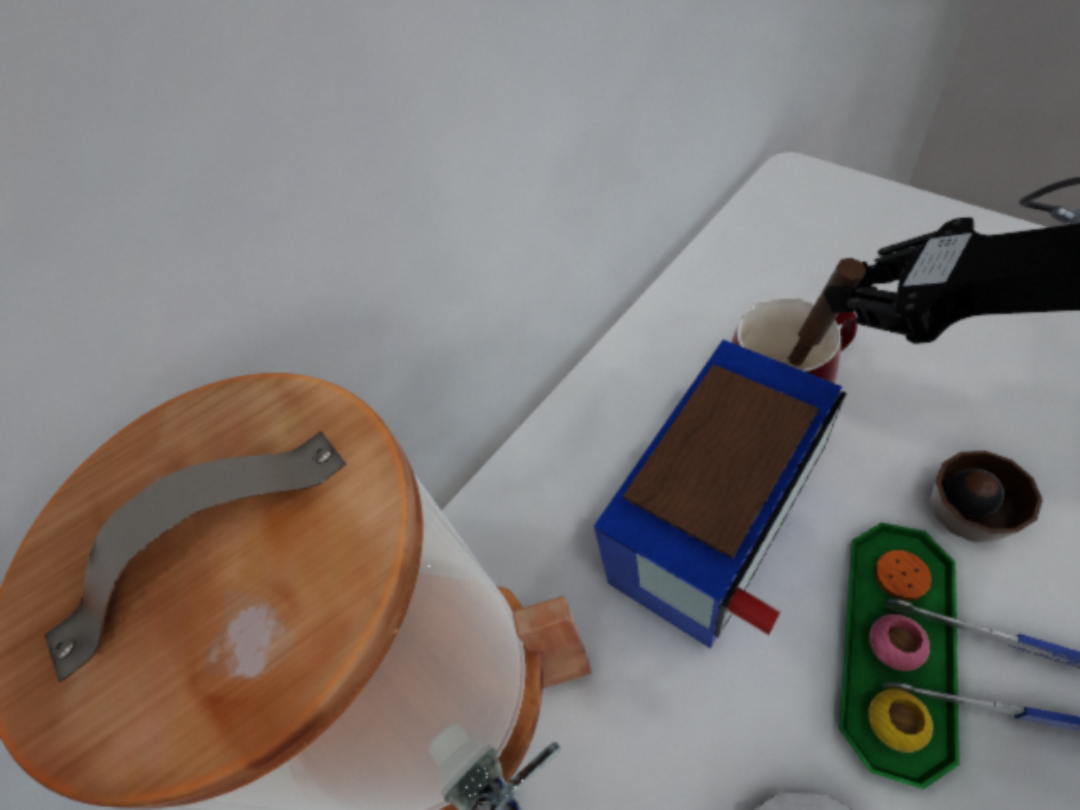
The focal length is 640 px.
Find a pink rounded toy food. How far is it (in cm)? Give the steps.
Pixel: (893, 640)
Opposite edges: (881, 661), (917, 624)
Size in pixels = √((917 − 881)² + (661 − 624)²) = 52 px
True size ≈ 3.5 cm
Distance from the camera = focal length × true size / size in pixels = 640 × 3.5 / 52 = 43.1 cm
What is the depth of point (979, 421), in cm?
53.6
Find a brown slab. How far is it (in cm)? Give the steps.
Pixel: (724, 469)
Opposite edges: (671, 425), (774, 484)
Size in pixels = √((774 − 671)² + (484 − 425)²) = 119 px
True size ≈ 7.7 cm
Distance from the camera = focal length × true size / size in pixels = 640 × 7.7 / 119 = 41.4 cm
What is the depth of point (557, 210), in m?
0.51
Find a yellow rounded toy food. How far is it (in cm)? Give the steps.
Pixel: (891, 709)
Opposite edges: (881, 740), (921, 700)
Size in pixels = √((921 − 881)² + (740 − 700)²) = 57 px
True size ≈ 3.6 cm
Distance from the camera = focal length × true size / size in pixels = 640 × 3.6 / 57 = 40.4 cm
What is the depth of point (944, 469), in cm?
48.5
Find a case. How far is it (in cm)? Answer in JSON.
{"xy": [689, 591], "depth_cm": 39.9}
